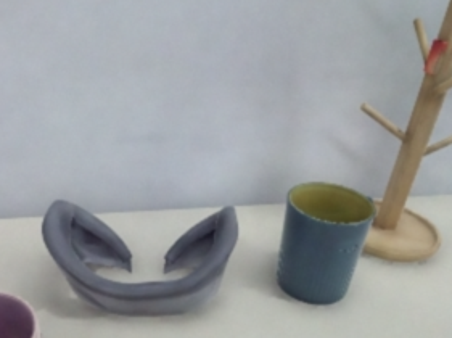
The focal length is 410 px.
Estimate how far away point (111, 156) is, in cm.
48.2
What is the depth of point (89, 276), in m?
0.345
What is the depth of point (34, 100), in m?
0.431
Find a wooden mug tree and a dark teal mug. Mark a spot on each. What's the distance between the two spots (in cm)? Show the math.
Wooden mug tree: at (417, 239), depth ≈ 49.5 cm
Dark teal mug: at (333, 239), depth ≈ 35.5 cm
Gap in the image plane ≈ 14.5 cm
Depth gap = 49.5 − 35.5 = 14.0 cm
Straight-line distance = √(gap in the image plane² + depth gap²) = √(14.5² + 14.0²) = 20.2 cm
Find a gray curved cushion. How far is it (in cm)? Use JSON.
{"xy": [61, 226], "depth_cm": 35.3}
